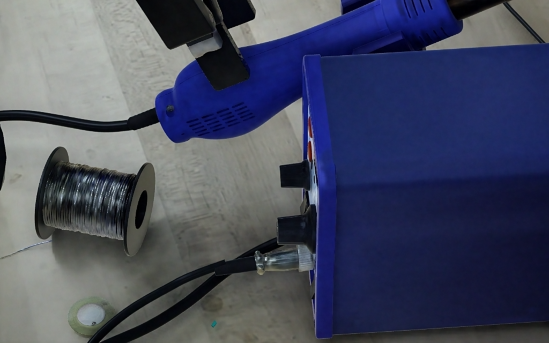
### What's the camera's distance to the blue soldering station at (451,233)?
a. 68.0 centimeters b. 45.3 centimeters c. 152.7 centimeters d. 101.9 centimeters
d. 101.9 centimeters

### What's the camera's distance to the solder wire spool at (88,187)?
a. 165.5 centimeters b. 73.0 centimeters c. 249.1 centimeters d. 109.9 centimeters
d. 109.9 centimeters

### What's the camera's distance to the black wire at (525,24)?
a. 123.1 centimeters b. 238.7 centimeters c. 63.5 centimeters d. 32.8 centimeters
a. 123.1 centimeters

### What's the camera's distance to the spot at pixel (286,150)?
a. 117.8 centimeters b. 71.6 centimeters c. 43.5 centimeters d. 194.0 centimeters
a. 117.8 centimeters

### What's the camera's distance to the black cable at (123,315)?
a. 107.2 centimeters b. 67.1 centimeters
a. 107.2 centimeters

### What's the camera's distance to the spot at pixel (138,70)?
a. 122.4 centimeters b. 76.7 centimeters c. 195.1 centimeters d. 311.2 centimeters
a. 122.4 centimeters

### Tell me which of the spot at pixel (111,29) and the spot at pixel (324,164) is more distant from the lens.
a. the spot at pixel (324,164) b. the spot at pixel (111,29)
b. the spot at pixel (111,29)

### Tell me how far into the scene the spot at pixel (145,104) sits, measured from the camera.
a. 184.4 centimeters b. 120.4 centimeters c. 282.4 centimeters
b. 120.4 centimeters

